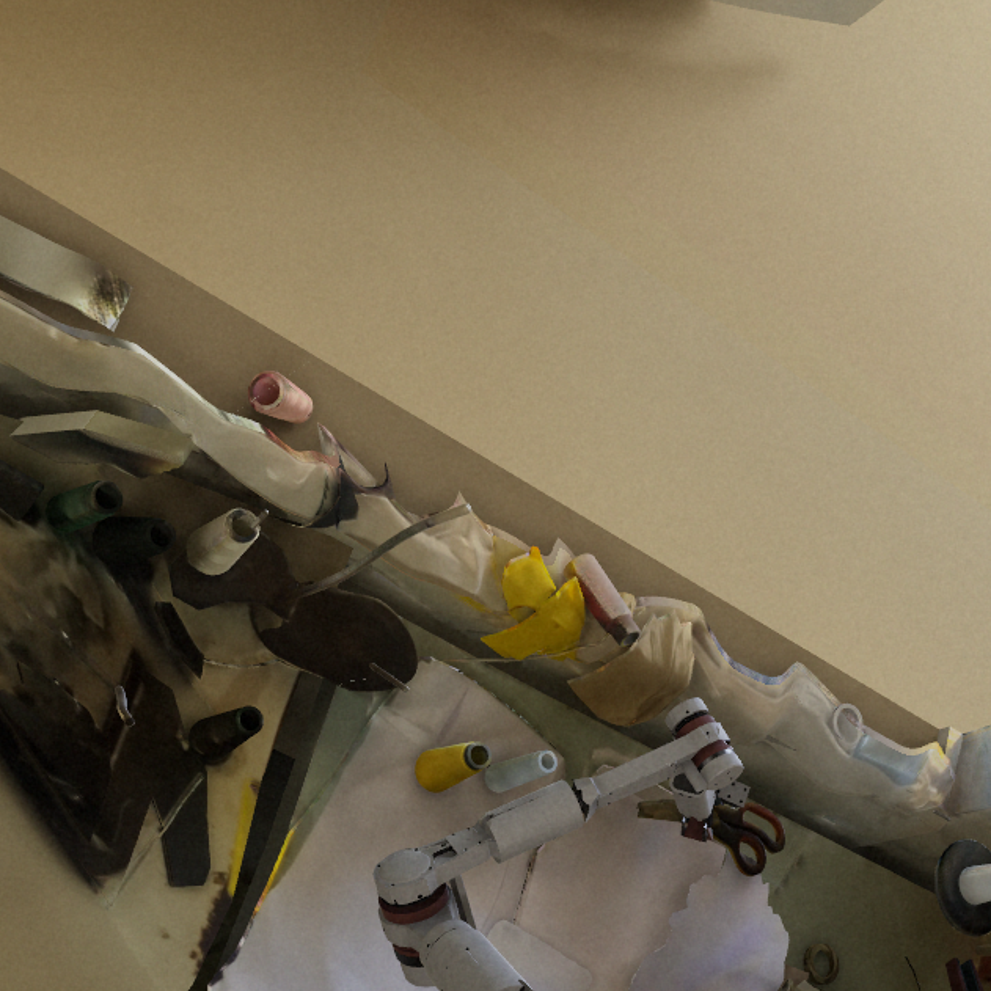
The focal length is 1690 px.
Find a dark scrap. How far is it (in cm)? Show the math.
Position in the image: (167, 779)
Opposite edges: (169, 744), (203, 885)
Size in the image = √((203 - 169)² + (885 - 744)²) = 145 px
True size ≈ 15.8 cm
Distance = focal length × true size / size in the image = 1690 × 15.8 / 145 = 184.2 cm
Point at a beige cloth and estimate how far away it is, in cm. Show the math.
Position in the image: (638, 687)
Opposite edges: (594, 712), (690, 635)
Size in the image = √((690 - 594)² + (712 - 635)²) = 123 px
True size ≈ 15.9 cm
Distance = focal length × true size / size in the image = 1690 × 15.9 / 123 = 218.5 cm
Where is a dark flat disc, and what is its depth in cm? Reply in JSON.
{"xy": [366, 647], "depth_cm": 196.8}
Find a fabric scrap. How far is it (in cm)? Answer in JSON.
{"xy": [7, 258], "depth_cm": 171.2}
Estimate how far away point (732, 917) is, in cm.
211.7
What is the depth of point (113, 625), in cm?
183.5
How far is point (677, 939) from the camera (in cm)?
209.5
